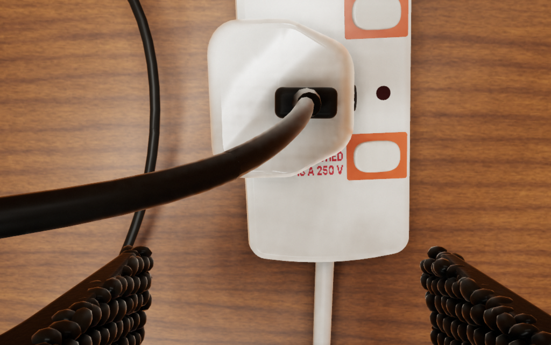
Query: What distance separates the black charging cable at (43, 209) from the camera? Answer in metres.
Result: Approx. 0.043 m.
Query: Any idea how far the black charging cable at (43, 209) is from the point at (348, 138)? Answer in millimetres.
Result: Approx. 115 mm.
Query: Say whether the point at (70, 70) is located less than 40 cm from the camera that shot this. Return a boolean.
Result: True
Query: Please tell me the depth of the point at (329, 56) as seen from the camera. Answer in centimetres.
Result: Approx. 13.6 cm.
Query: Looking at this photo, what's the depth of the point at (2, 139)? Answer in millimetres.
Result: Approx. 199 mm.
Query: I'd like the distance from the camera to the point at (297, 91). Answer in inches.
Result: Approx. 4.5 in.
